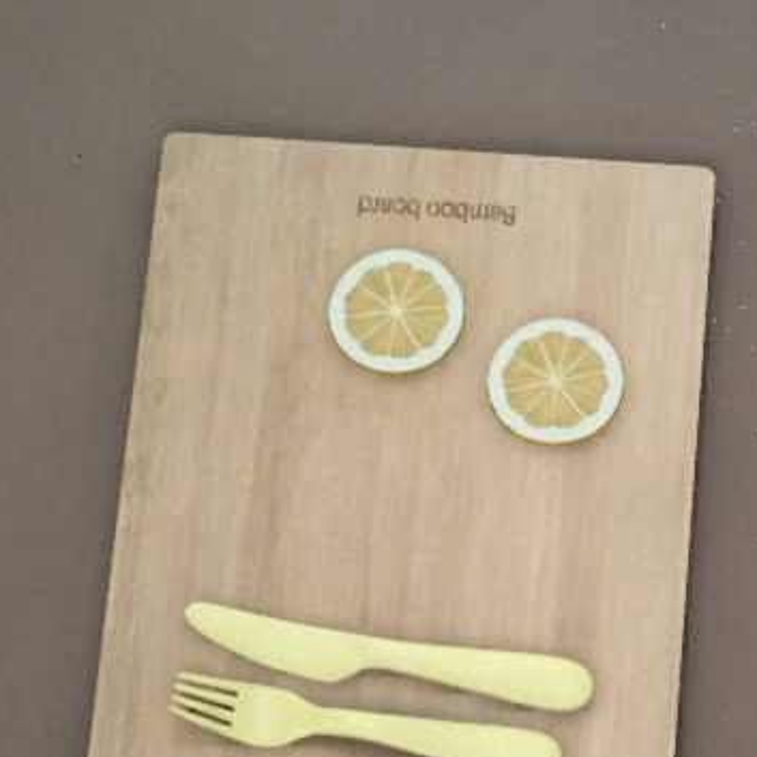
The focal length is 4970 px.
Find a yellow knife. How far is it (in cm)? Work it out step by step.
Location: (550, 678)
Edge pixels: (197, 632), (591, 692)
Size in the image = √((591 - 197)² + (692 - 632)²) = 399 px
Actual size ≈ 16.5 cm
Depth = focal length · actual size / size in the image = 4970 · 16.5 / 399 = 205.5 cm
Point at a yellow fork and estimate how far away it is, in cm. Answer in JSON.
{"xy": [436, 738], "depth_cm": 203.1}
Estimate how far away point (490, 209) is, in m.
2.139
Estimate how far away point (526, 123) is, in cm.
217.5
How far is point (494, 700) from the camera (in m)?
2.047
